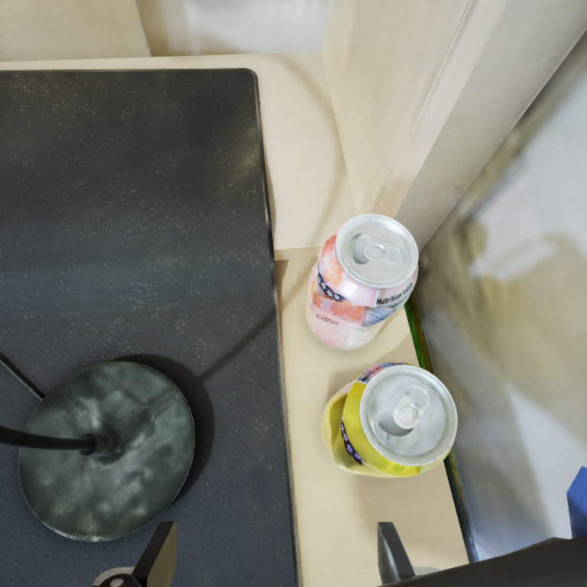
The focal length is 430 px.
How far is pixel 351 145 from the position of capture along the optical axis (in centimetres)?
39.2

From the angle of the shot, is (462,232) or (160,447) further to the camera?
(462,232)

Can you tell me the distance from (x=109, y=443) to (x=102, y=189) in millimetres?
218

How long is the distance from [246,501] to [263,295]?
16.4 cm

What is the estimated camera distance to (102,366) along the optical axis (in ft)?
1.067

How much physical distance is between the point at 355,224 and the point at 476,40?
0.386ft

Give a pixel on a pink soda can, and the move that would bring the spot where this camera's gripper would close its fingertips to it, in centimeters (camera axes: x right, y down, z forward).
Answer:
[379,276], offset (6.1, -11.8, 7.1)

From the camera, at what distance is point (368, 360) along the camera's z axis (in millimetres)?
368

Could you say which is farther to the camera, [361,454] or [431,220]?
[431,220]

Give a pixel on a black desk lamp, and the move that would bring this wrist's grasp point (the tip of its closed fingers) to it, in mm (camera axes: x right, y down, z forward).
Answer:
(113, 450), offset (-119, 3, 104)

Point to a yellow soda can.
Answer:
(413,437)

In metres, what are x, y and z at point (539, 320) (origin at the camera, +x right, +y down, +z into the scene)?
(0.401, 0.044, 0.695)

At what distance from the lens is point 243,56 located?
1.518 feet

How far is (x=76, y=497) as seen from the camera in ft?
0.957

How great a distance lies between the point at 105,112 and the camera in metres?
0.416

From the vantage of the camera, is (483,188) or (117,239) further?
(483,188)

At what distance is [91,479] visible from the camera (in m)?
0.296

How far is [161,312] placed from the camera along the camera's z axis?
0.363 meters

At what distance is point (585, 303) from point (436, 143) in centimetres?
33.6

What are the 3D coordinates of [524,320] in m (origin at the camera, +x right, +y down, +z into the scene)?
(0.396, 0.046, 0.731)
